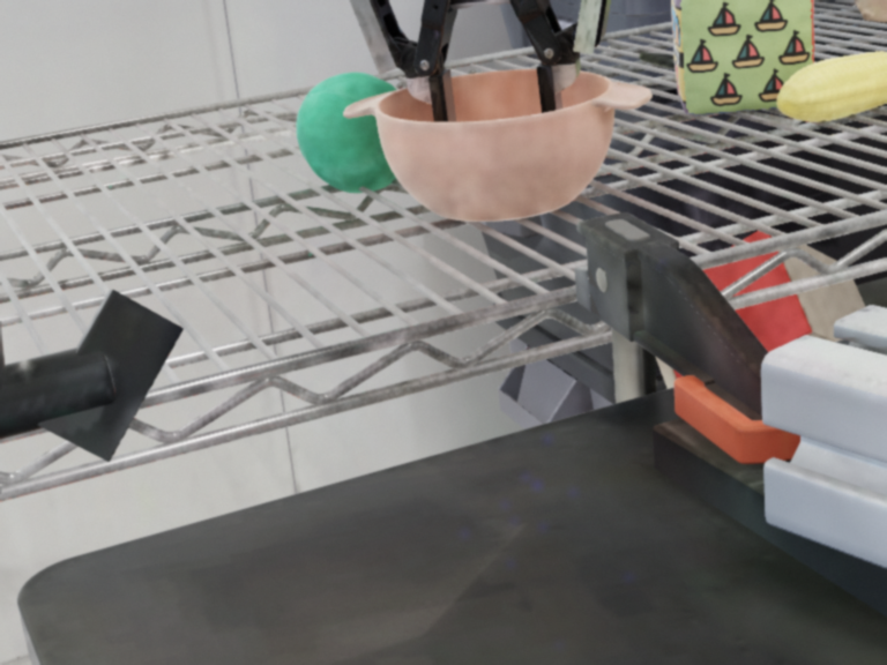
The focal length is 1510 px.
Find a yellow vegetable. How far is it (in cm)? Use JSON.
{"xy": [844, 79], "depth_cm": 86.0}
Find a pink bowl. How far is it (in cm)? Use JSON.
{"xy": [507, 151], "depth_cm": 70.7}
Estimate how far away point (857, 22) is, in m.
1.17
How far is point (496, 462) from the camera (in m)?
0.39
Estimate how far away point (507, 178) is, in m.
0.71
